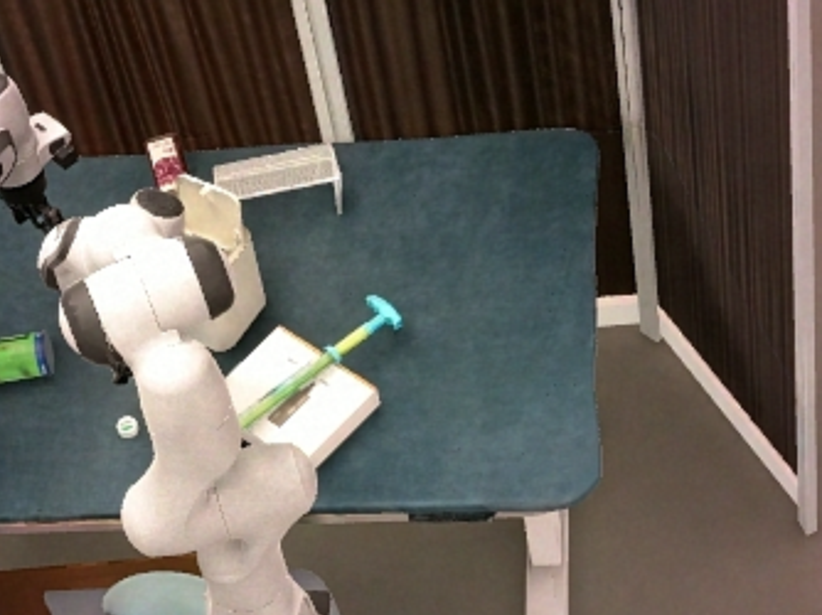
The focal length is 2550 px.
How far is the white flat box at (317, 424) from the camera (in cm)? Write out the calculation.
True size ≈ 10.4 cm
Edges: (294, 393), (334, 447)
Size in pixels = √((334 - 294)² + (447 - 393)²) = 67 px
Distance from the camera = focal length × true size / size in pixels = 2550 × 10.4 / 67 = 395.8 cm
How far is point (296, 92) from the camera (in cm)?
420.9
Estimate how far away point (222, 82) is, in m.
4.20
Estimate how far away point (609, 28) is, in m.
4.04
